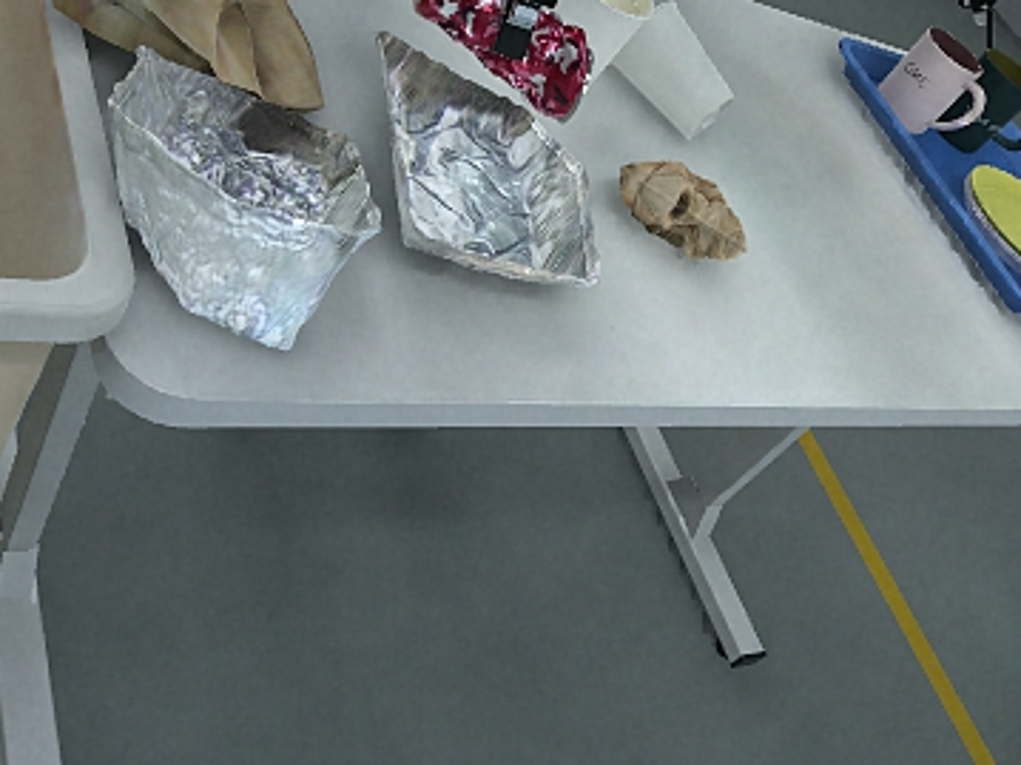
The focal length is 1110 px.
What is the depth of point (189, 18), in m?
0.68
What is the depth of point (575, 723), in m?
1.50
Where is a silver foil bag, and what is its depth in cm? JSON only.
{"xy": [186, 140], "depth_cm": 65.8}
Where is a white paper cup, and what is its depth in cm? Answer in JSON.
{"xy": [698, 98], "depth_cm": 98.0}
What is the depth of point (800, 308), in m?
0.94
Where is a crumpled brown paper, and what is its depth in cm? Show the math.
Position in the image: (661, 197)
Edges: (623, 167), (746, 249)
Span in the image = √((746 - 623)² + (249 - 167)²) = 148 px
Physical span ≈ 11.4 cm
Depth = focal length · physical span / span in the image = 1110 · 11.4 / 148 = 85.5 cm
